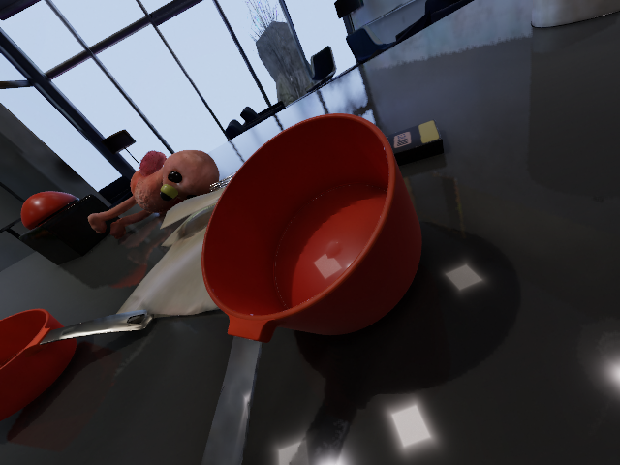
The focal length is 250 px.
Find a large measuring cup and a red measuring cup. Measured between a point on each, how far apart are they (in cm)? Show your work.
Large measuring cup: pixel (317, 205), depth ≈ 14.9 cm
Red measuring cup: pixel (25, 332), depth ≈ 21.0 cm
Offset in the image plane ≈ 26.3 cm
Depth offset = 21.0 - 14.9 = 6.1 cm
Total distance = √(offset in the image plane² + depth offset²) = √(26.3² + 6.1²) = 27.0 cm
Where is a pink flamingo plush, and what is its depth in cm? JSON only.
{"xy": [197, 176], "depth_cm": 35.5}
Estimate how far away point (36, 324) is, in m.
0.210
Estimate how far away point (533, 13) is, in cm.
29.5
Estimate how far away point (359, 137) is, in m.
0.102
